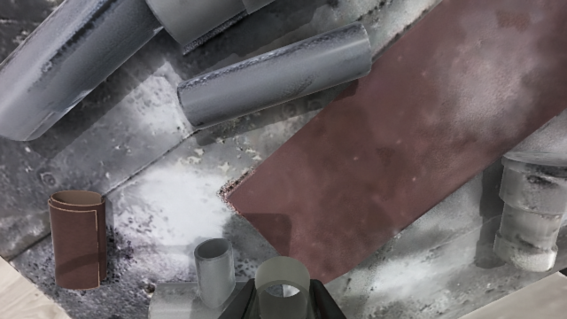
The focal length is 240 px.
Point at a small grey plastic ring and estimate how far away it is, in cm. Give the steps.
Location: (298, 278)
Endpoints: (256, 287), (309, 287)
Size in the image = 309 - 256 = 53 px
True size ≈ 1.8 cm
Depth = focal length × true size / size in the image = 240 × 1.8 / 53 = 8.2 cm
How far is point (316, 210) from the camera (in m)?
0.161
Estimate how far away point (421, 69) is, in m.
0.138
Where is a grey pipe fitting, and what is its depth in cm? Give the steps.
Location: (541, 179)
Endpoints: (526, 270), (537, 150)
Size in the image = √((537 - 526)² + (270 - 150)²) = 121 px
True size ≈ 7.2 cm
Depth = focal length × true size / size in the image = 240 × 7.2 / 121 = 14.3 cm
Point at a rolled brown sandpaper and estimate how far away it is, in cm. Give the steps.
Location: (77, 259)
Endpoints: (76, 189), (79, 289)
Size in the image = √((79 - 76)² + (289 - 189)²) = 100 px
True size ≈ 6.6 cm
Depth = focal length × true size / size in the image = 240 × 6.6 / 100 = 15.8 cm
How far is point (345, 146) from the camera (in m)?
0.150
